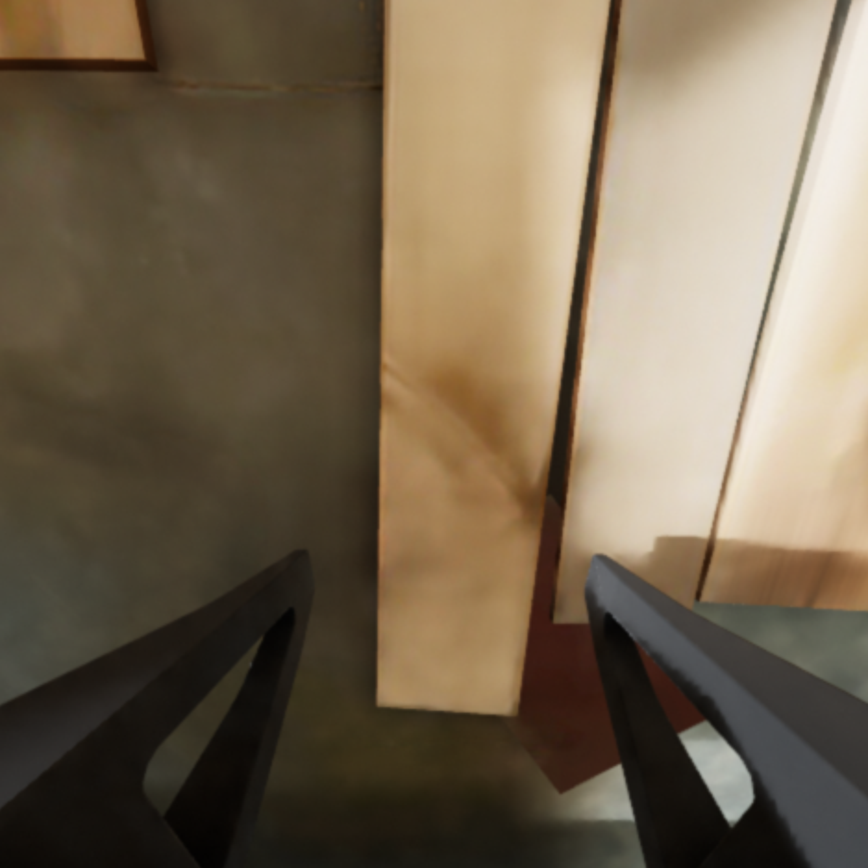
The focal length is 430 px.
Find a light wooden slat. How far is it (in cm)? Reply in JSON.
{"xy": [480, 128], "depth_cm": 11.1}
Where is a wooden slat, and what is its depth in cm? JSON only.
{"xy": [694, 293], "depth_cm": 12.2}
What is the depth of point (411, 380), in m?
0.13
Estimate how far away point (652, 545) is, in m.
0.14
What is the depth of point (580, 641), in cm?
16.0
